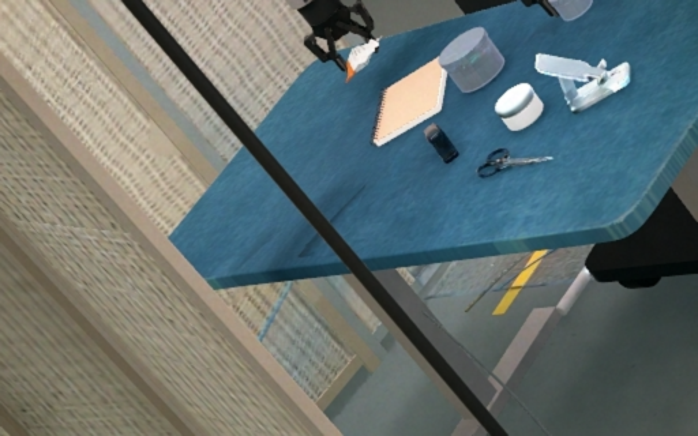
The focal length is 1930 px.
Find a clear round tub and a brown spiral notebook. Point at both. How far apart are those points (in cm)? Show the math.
Clear round tub: at (490, 60), depth ≈ 340.0 cm
Brown spiral notebook: at (430, 87), depth ≈ 353.3 cm
Offset across the image ≈ 10.7 cm
Depth offset = 353.3 − 340.0 = 13.3 cm
Straight-line distance = √(offset across the image² + depth offset²) = √(10.7² + 13.3²) = 17.1 cm
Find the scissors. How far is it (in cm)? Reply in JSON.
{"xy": [505, 161], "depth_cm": 310.6}
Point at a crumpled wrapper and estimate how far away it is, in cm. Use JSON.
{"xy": [361, 59], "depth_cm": 367.5}
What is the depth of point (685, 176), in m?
3.087
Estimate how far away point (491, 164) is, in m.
3.125
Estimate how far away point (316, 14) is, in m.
3.650
